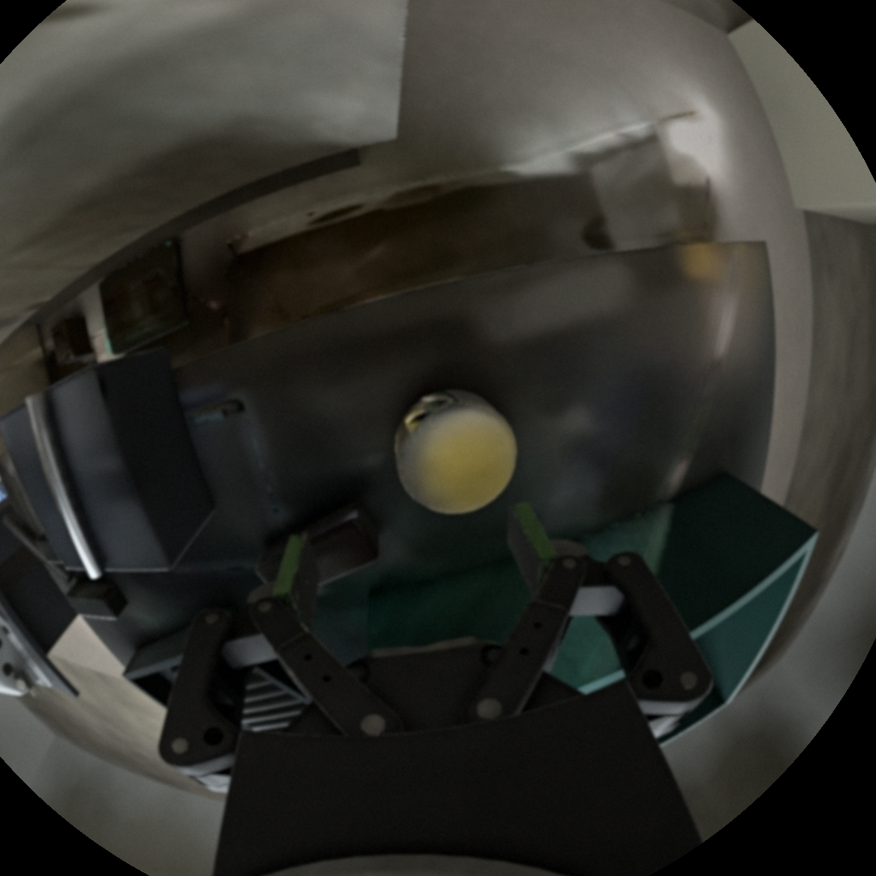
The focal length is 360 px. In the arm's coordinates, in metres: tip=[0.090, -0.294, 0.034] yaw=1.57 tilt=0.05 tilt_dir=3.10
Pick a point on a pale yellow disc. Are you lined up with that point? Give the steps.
Pale yellow disc: pixel (439, 452)
Going straight down, the gripper lands at: (404, 485)
Gap right in the image ≈ 0.021 m
Gap up in the image ≈ 0.018 m
Image right, in the arm's axes = (cos(yaw), sin(yaw)) = (cos(1.57), sin(1.57)) = (0.001, 1.000)
Image up, in the arm's axes = (-sin(yaw), cos(yaw)) = (-1.000, 0.001)
Move = gap right × image right + gap up × image up = 0.021 × (0.001, 1.000) + 0.018 × (-1.000, 0.001) = (-0.018, 0.021) m
Goal = tip + move = (0.090, -0.294) + (-0.018, 0.021) = (0.072, -0.273) m
Distance to move = √((-0.018)² + 0.021²) = 0.028 m
Lined up (within 0.02 m)? 0.028 ≥ 0.02, so no
